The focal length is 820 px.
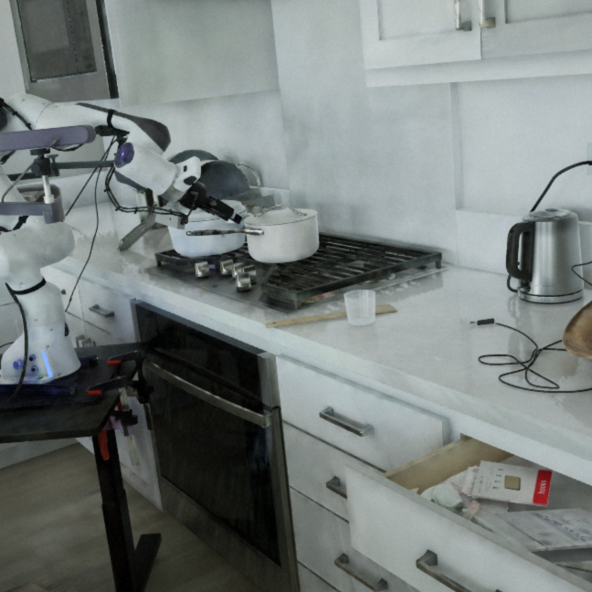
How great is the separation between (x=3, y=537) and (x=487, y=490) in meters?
2.144

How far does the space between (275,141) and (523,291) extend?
49.33 inches

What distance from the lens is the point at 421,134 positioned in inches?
86.84

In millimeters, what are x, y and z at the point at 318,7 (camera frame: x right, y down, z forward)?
(66, -847, 2433)

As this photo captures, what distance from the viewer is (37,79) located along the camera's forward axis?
2862 mm

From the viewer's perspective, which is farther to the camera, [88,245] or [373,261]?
[88,245]

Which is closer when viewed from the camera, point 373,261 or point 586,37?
point 586,37

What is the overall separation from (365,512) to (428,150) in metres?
1.172

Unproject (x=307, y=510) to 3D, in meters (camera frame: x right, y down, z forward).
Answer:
(0.027, 0.503, 1.927)

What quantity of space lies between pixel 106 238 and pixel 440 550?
2.213 meters

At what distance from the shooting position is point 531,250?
1.794m

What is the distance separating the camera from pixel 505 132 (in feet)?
6.588

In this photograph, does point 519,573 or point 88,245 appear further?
point 88,245

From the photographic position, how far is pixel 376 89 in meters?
2.308

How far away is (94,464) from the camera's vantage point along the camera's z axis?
3.388 m

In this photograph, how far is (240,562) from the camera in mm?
2284

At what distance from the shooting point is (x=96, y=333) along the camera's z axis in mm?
2852
